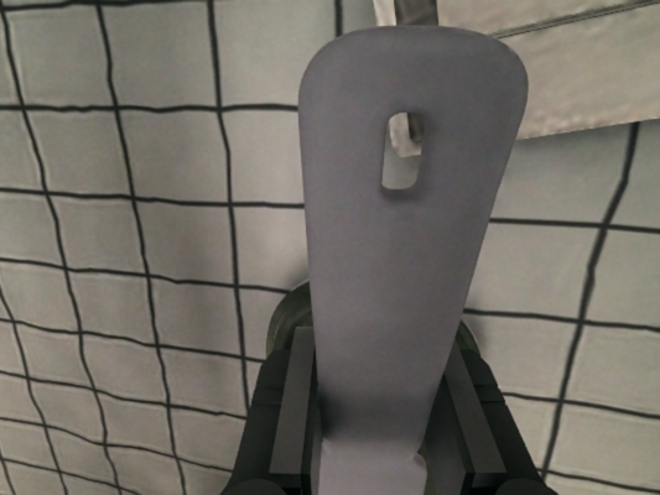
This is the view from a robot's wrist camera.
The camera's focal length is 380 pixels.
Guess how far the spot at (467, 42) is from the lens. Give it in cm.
Approx. 3.6 cm
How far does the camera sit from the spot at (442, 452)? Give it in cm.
Approx. 7.4 cm
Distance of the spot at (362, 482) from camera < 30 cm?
Yes
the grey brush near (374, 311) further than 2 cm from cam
Yes
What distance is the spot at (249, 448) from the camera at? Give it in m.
Approx. 0.069 m
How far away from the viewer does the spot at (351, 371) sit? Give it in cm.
Approx. 7.2 cm
